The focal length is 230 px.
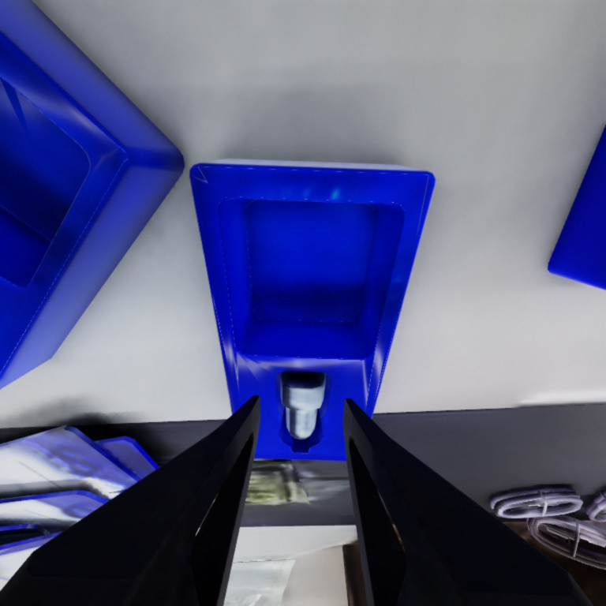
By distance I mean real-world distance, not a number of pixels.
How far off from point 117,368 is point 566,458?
0.359 metres

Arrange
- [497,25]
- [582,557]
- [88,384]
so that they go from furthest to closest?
[582,557], [88,384], [497,25]

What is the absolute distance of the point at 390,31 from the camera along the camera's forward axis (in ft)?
0.256

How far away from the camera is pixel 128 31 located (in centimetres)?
7.9

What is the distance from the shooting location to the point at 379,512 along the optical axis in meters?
0.079

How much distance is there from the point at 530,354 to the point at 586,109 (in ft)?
0.405

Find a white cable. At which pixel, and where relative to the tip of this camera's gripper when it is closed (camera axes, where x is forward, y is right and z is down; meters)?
(532, 506), offset (0.118, 0.224, 0.149)

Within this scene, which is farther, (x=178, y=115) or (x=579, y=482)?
(x=579, y=482)

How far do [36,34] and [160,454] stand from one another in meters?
0.256

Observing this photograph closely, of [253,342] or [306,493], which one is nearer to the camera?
[253,342]

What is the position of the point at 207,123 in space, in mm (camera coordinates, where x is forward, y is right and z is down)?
(91, -37, -70)

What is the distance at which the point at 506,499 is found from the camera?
0.721ft

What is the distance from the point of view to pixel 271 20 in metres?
0.077

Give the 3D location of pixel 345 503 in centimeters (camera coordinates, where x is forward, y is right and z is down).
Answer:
(24.3, 4.4, 21.0)

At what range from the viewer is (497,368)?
0.149 meters

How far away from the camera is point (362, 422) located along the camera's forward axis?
0.270 ft

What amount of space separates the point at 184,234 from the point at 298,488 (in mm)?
245

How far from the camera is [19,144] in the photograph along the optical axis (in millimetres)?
92
